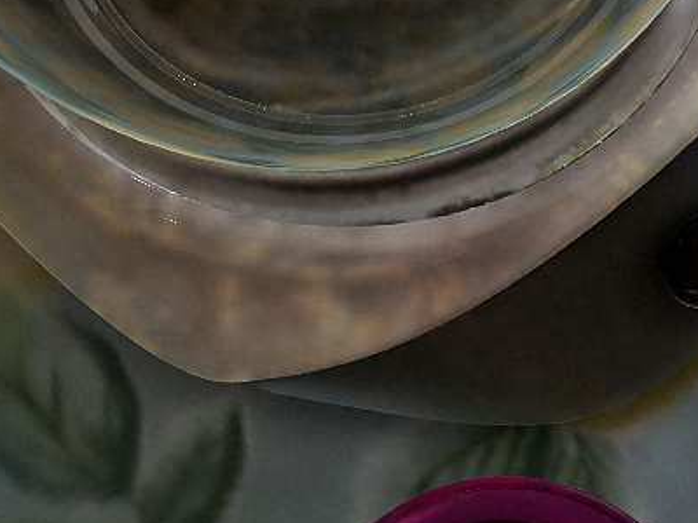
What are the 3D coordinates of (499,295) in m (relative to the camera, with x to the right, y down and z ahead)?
(0.027, 0.006, 0.196)

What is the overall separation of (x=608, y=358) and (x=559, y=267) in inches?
1.05

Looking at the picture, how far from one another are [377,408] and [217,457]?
37 millimetres

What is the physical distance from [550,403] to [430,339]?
1.33 inches

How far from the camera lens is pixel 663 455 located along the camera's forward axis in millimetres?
226

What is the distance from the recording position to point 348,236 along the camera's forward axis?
0.187m

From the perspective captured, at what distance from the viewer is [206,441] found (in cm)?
24.2

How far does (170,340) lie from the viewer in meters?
0.217

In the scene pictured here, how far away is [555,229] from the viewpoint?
18.8cm

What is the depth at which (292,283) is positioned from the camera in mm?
194

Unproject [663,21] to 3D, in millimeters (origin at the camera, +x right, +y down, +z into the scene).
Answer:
(57, -43, 192)

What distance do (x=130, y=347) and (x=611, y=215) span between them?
0.112m

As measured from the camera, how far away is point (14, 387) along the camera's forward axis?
25.1 cm

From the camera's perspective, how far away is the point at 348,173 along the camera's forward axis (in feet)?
0.640

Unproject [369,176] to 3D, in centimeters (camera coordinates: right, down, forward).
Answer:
(0.4, -1.5, 19.4)

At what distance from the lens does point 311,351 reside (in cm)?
20.6
